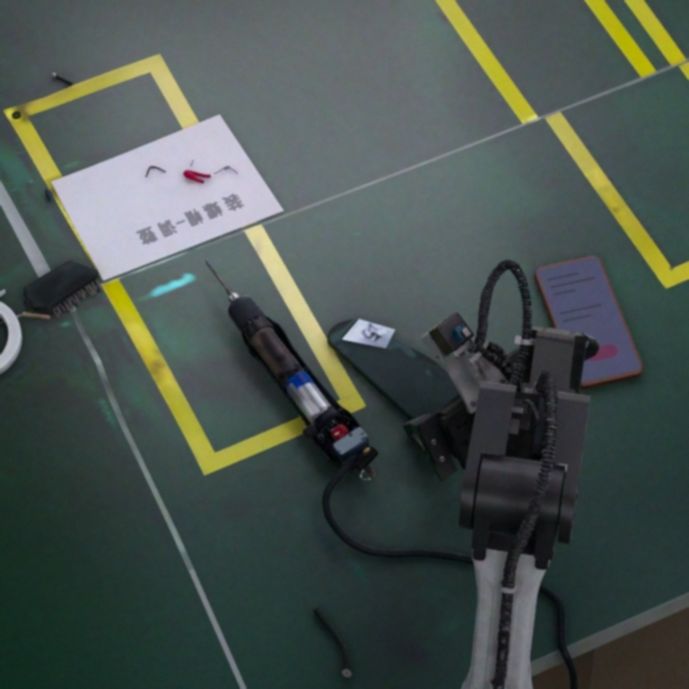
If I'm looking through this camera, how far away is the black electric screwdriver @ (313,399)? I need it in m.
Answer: ~2.30m
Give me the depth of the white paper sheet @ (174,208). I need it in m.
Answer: ~2.50m
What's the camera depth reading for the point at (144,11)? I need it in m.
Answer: ~2.67m
